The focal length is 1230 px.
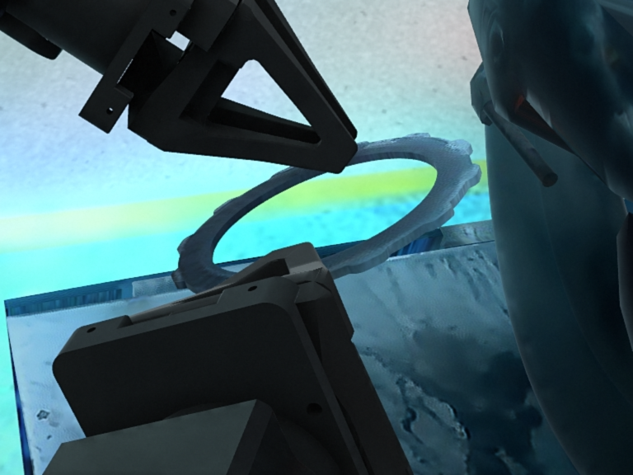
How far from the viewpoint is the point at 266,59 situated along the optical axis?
0.47m

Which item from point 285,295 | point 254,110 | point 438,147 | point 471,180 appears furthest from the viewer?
point 254,110

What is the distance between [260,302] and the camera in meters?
0.28

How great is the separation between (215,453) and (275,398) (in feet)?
0.13

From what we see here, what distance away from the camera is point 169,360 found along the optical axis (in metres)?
0.30

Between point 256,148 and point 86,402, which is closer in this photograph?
point 86,402

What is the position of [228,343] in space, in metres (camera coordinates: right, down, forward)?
(-0.021, 0.025, 0.292)

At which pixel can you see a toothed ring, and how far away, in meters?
[452,186], 0.440 meters

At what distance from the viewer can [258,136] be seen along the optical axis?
49.7 centimetres

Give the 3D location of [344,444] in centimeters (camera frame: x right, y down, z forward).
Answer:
(0.7, 5.0, 29.9)

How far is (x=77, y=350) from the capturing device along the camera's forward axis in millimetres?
301

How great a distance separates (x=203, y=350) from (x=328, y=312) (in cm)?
3.5

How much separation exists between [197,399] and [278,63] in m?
0.20

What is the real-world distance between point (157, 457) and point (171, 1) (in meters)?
0.22

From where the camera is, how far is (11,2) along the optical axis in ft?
1.54

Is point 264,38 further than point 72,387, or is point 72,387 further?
point 264,38

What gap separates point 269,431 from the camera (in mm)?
267

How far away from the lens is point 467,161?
17.95 inches
